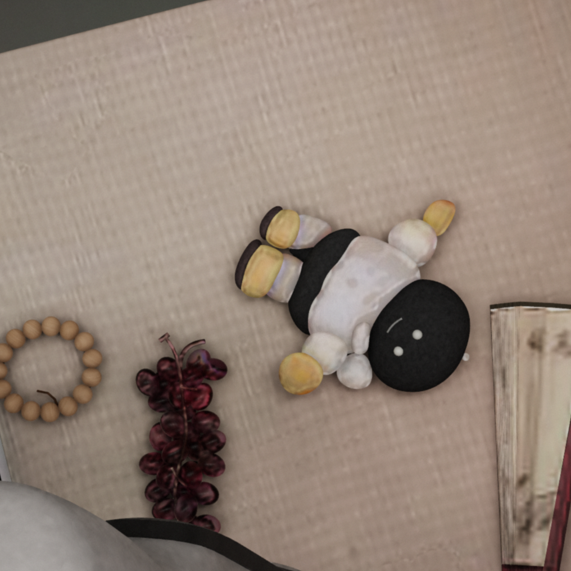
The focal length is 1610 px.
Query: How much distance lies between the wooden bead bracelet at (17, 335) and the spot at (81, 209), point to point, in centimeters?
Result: 10.7cm
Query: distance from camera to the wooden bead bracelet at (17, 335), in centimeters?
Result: 119.0cm
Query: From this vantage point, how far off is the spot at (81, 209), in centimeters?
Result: 121.4cm
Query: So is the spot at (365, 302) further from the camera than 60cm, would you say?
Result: Yes
